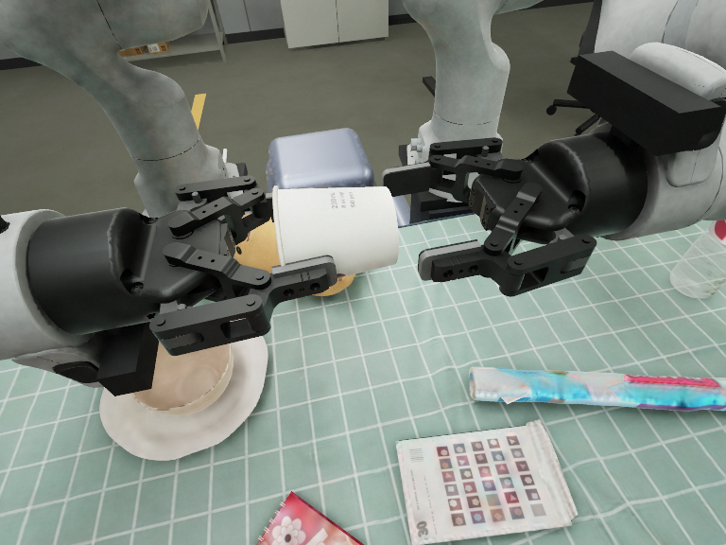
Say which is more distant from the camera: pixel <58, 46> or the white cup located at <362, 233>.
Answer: pixel <58, 46>
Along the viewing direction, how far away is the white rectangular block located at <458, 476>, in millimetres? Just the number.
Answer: 416
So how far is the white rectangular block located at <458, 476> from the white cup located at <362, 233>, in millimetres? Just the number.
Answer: 309
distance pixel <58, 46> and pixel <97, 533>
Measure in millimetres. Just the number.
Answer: 542
